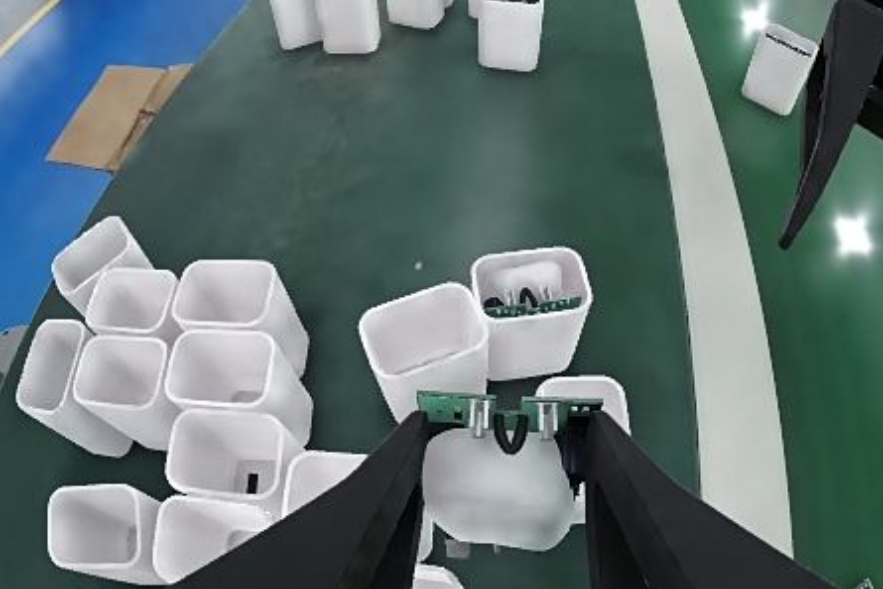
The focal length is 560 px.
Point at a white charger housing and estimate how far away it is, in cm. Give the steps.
Pixel: (544, 342)
Endpoints: (484, 319), (589, 304)
Span in pixels = √((589 − 484)² + (319 − 304)²) = 106 px
Physical span ≈ 3.8 cm
Distance from the camera = focal length × physical span ÷ span in pixels = 560 × 3.8 ÷ 106 = 20.1 cm
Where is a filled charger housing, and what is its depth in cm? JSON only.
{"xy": [421, 6], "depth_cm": 39.7}
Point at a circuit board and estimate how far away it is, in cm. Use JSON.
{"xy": [487, 484], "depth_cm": 9.4}
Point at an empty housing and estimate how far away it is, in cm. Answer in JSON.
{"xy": [137, 379], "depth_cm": 20.0}
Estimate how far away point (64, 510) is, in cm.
13.6
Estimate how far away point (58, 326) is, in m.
0.178
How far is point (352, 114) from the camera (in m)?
0.344
